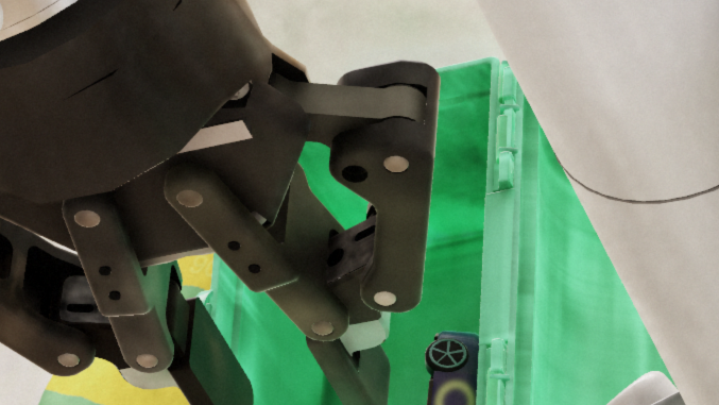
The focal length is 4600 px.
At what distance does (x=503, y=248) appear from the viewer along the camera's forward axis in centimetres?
112.7

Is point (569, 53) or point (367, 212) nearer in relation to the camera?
point (569, 53)

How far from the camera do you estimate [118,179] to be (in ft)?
3.29

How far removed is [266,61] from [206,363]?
0.347 ft

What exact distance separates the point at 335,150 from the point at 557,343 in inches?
5.45

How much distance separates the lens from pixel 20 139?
39.09 inches

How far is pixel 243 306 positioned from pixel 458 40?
0.439 feet

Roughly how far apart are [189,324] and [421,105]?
0.10 m

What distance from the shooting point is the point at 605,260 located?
117.2cm

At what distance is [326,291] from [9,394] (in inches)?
8.18

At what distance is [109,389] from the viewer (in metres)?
1.23

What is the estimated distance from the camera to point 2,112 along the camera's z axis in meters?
0.99

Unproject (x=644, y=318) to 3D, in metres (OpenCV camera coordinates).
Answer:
(0.039, 0.016, 0.636)

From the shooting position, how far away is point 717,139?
0.60 meters

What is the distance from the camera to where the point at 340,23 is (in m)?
1.28

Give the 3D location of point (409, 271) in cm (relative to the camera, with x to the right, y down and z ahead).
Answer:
(1.1, 1.6, 105.4)

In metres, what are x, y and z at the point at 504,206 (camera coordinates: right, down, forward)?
(0.036, 0.001, 1.135)

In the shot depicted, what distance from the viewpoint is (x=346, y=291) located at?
1070 millimetres
